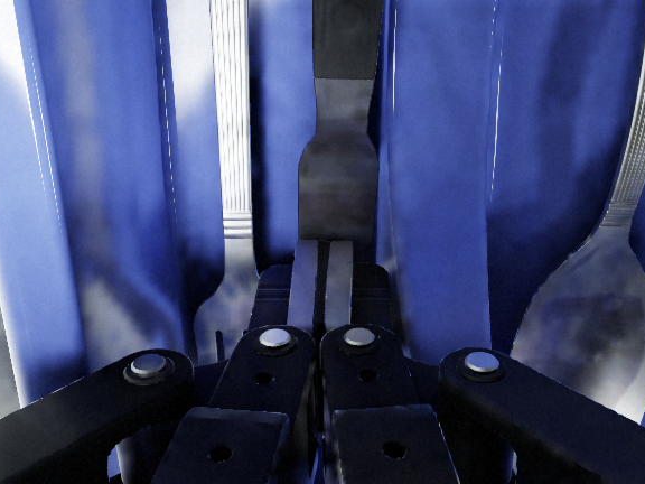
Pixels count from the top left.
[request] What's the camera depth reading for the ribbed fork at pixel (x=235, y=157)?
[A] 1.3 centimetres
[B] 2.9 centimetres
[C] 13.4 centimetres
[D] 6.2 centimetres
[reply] C
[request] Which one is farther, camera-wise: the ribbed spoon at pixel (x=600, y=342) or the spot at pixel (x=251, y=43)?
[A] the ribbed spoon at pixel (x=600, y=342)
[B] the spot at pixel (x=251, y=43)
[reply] A
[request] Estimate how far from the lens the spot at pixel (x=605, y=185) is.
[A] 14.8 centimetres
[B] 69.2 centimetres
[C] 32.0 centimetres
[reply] A
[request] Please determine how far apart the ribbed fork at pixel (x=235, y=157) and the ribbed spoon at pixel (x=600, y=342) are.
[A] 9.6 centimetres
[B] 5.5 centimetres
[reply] A
